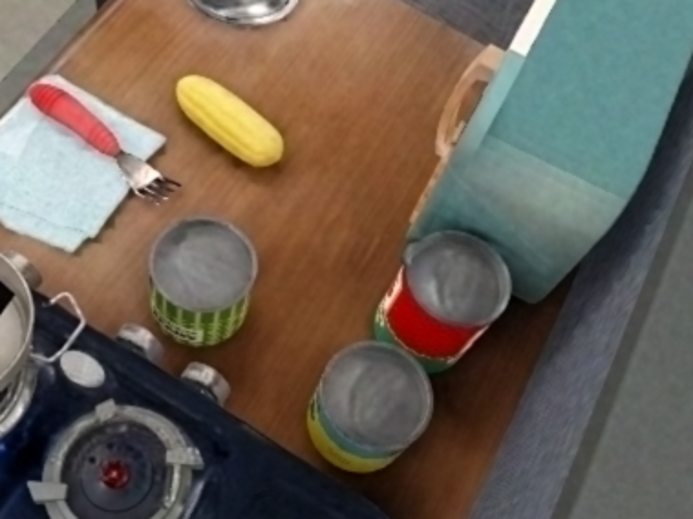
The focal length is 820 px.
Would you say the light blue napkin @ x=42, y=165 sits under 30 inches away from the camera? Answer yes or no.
yes
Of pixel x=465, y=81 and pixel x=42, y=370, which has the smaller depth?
Pixel x=42, y=370 is the nearer one.
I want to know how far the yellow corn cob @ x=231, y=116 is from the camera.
I'd say 22.1 inches.
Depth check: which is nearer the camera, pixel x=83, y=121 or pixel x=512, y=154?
The closer one is pixel x=512, y=154.
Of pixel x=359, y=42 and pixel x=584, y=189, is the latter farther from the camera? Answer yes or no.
no
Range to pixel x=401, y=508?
19.2 inches or so.
